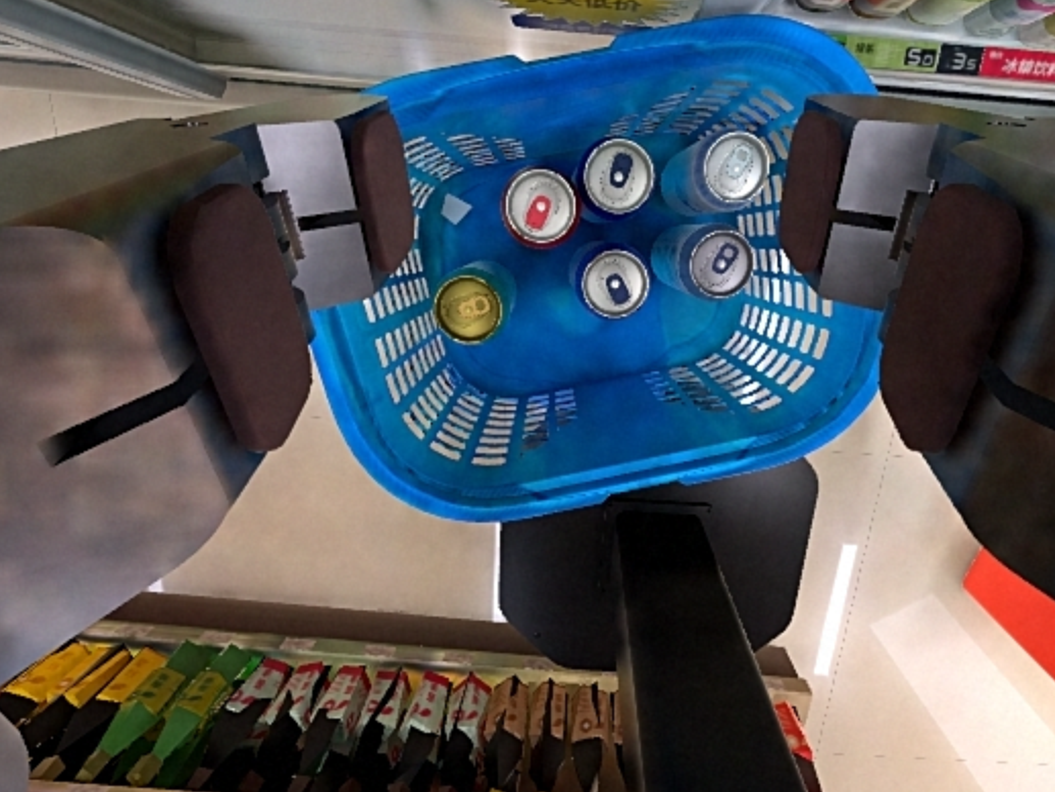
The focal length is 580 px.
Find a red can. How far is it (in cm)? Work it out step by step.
Position in the image: (531, 219)
Edges: (540, 165), (540, 248)
Size in the image = 248 − 165 = 83 px
Actual size ≈ 6.3 cm
Distance = focal length × actual size ÷ size in the image = 580 × 6.3 ÷ 83 = 44.0 cm
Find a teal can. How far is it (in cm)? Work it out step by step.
Position in the image: (460, 313)
Edges: (432, 302), (513, 302)
Size in the image = 513 − 432 = 81 px
Actual size ≈ 6.7 cm
Distance = focal length × actual size ÷ size in the image = 580 × 6.7 ÷ 81 = 48.0 cm
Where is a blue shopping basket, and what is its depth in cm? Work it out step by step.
Position in the image: (482, 96)
Edges: (563, 55), (644, 487)
Size in the image = √((644 − 563)² + (487 − 55)²) = 440 px
Actual size ≈ 30.2 cm
Distance = focal length × actual size ÷ size in the image = 580 × 30.2 ÷ 440 = 39.8 cm
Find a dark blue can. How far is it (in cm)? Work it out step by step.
Position in the image: (615, 180)
Edges: (604, 137), (624, 220)
Size in the image = √((624 − 604)² + (220 − 137)²) = 85 px
Actual size ≈ 6.5 cm
Distance = focal length × actual size ÷ size in the image = 580 × 6.5 ÷ 85 = 44.4 cm
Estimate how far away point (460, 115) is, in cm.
38.2
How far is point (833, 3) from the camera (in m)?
0.58
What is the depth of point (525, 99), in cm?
37.7
